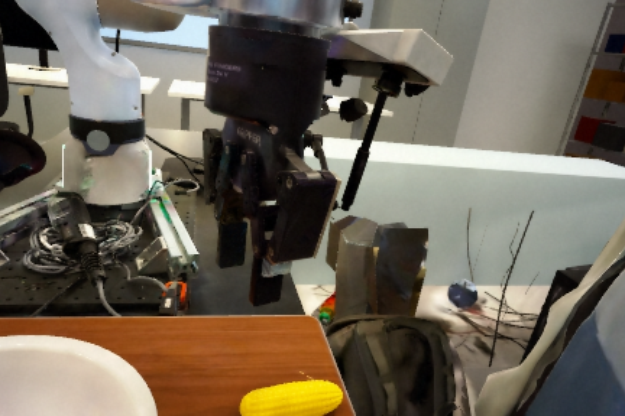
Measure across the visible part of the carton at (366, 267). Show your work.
Real size ≈ 31.0 cm
Edges: (331, 267), (424, 267)
Size in the image = 424 − 331 = 93 px
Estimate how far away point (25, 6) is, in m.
0.622
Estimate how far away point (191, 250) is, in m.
0.608
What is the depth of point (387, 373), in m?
0.963
